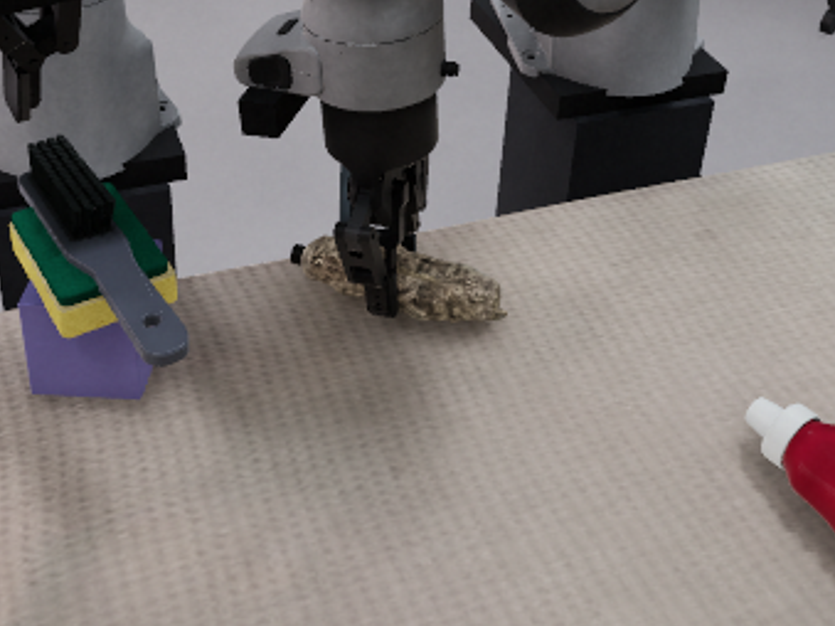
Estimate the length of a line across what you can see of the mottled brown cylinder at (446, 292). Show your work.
Actual span: about 7.8 cm
Edges: (397, 278), (507, 310)
Apparent span = sqrt((507 - 397)^2 + (310 - 278)^2) = 115 px
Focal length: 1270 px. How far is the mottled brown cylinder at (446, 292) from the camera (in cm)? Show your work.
Depth = focal length * actual span / apparent span = 1270 * 7.8 / 115 = 86.1 cm
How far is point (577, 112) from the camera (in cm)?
112.3
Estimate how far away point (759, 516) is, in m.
0.748
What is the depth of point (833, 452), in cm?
73.6
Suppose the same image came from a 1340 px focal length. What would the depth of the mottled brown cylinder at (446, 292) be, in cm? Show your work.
Depth = focal length * actual span / apparent span = 1340 * 7.8 / 115 = 90.9 cm
